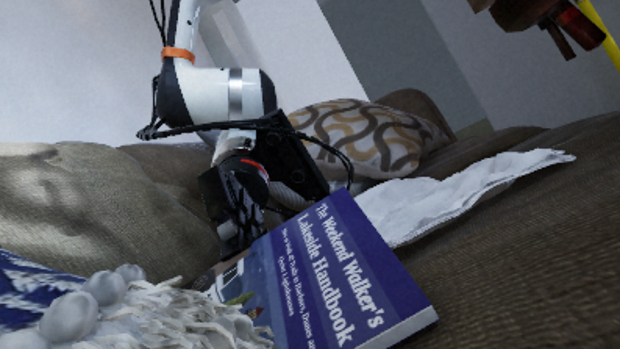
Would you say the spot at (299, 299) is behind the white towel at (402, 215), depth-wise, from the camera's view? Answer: no
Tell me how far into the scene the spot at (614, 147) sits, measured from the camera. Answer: 27.1 centimetres
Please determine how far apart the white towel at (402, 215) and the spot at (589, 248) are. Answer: 19.6 centimetres
